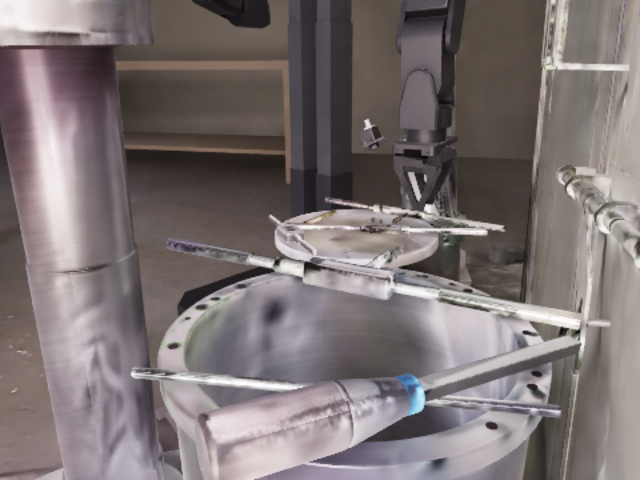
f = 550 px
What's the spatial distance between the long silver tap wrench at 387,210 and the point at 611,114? 38.9 cm
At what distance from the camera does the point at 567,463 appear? 61.5 cm
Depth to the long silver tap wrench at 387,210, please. 85.3 cm
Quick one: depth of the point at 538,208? 105.2 cm
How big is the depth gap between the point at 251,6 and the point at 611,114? 84.1 cm
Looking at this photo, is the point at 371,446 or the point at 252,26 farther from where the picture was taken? the point at 252,26
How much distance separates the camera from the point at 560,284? 73.4 cm
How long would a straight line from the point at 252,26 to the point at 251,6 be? 4.6 cm
